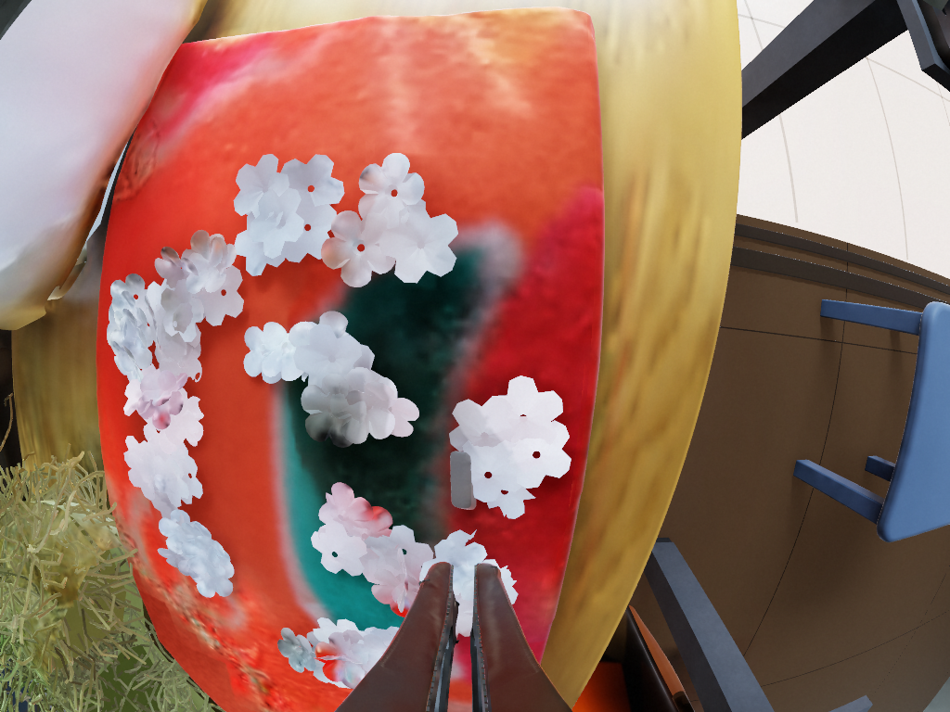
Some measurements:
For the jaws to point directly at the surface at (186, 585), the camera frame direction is down.
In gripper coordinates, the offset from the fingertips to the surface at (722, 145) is 9 centimeters right, 10 centimeters up and 8 centimeters forward.
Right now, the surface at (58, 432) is 26 centimeters from the gripper tips.
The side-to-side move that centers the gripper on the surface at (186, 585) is 14 centimeters left.
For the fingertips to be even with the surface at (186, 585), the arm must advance 3 centimeters.
